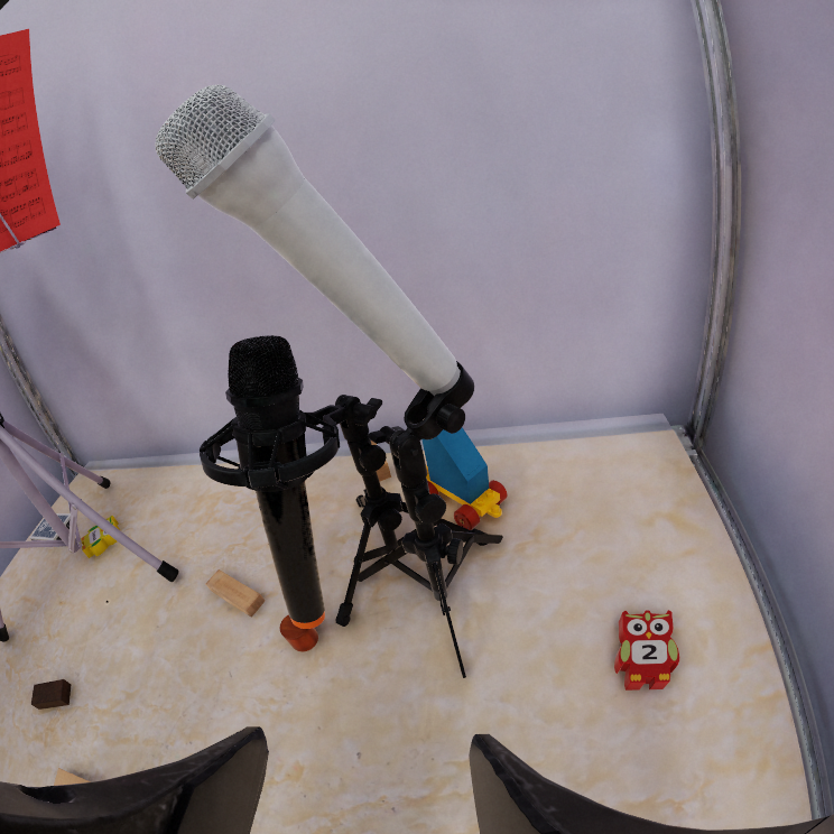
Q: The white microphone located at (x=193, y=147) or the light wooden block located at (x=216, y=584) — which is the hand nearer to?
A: white microphone
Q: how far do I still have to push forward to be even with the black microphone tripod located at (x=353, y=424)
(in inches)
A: 10.3
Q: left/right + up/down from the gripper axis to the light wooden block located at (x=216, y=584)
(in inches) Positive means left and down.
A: [+7.8, +8.1]
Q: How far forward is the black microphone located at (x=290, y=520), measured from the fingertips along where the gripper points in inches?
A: 7.5
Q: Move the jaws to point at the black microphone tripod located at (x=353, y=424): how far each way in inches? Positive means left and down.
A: [+1.0, +0.0]
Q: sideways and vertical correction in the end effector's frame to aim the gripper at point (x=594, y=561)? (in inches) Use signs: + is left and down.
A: [-8.3, +5.8]
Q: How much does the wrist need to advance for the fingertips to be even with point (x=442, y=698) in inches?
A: 6.2
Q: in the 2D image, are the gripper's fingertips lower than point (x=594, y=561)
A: yes
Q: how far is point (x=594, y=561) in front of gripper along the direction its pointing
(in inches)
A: 10.4
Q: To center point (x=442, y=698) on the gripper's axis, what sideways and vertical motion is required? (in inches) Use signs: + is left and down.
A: [-1.9, +8.3]
